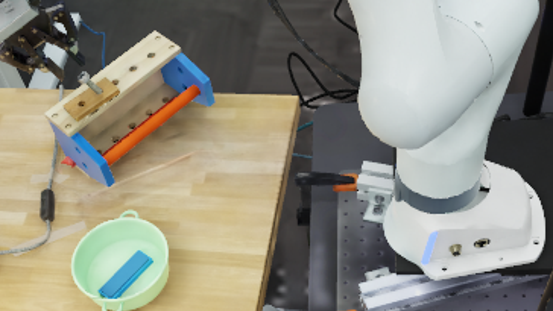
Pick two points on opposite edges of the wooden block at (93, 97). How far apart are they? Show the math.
Real size ≈ 8.8 cm
Edges: (70, 113), (113, 84)
Size in pixels = √((113 - 70)² + (113 - 84)²) = 52 px
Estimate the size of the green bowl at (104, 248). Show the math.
Real size ≈ 15.5 cm
Edges: (89, 297), (157, 229)
Size in pixels = √((157 - 89)² + (297 - 229)²) = 96 px
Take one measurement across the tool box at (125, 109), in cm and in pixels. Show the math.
Real size ≈ 29.0 cm
Edges: (60, 162), (189, 59)
Size in pixels = √((189 - 60)² + (162 - 59)²) = 165 px
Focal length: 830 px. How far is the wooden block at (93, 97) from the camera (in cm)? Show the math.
Distance = focal length · real size / size in pixels = 830 · 8.8 / 52 = 140.5 cm
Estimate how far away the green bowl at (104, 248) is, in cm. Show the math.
Distance = focal length · real size / size in pixels = 830 · 15.5 / 96 = 134.0 cm
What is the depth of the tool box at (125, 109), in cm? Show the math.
Distance = focal length · real size / size in pixels = 830 · 29.0 / 165 = 145.9 cm
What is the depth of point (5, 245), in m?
1.41
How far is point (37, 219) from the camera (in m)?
1.43
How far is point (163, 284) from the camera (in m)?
1.30
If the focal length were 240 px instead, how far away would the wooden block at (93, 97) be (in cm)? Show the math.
Distance = focal length · real size / size in pixels = 240 · 8.8 / 52 = 40.6 cm
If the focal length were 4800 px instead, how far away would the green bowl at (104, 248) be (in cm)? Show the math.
Distance = focal length · real size / size in pixels = 4800 · 15.5 / 96 = 775.0 cm
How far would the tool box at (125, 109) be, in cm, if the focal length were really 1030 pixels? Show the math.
Distance = focal length · real size / size in pixels = 1030 · 29.0 / 165 = 181.0 cm
